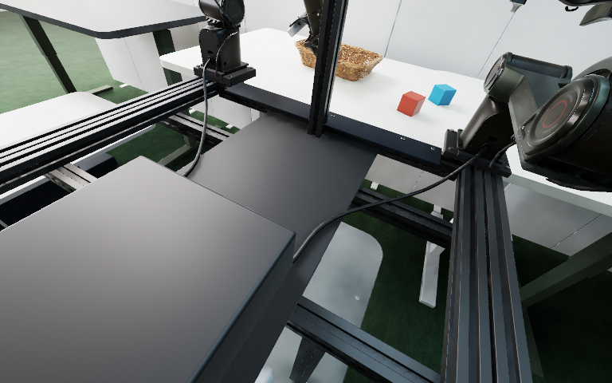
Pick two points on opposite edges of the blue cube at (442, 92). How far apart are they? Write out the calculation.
Actual size ≈ 7.3 cm
Edges: (436, 105), (447, 84)
Size in the image = √((447 - 436)² + (105 - 84)²) = 24 px
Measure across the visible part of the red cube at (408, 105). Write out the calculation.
Actual size ≈ 6.8 cm
Edges: (405, 114), (415, 92)
Size in the image = √((415 - 405)² + (114 - 92)²) = 24 px
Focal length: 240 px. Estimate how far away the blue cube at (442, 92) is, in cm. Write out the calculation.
Depth = focal length × actual size / size in the image = 240 × 7.3 / 24 = 73.0 cm
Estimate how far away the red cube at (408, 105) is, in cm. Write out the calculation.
Depth = focal length × actual size / size in the image = 240 × 6.8 / 24 = 68.0 cm
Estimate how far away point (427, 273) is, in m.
1.155
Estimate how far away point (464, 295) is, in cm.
26.7
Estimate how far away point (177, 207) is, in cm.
25.5
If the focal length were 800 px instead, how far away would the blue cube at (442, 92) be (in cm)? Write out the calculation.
Depth = focal length × actual size / size in the image = 800 × 7.3 / 24 = 243.3 cm
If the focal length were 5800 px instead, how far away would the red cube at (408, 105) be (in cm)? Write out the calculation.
Depth = focal length × actual size / size in the image = 5800 × 6.8 / 24 = 1643.3 cm
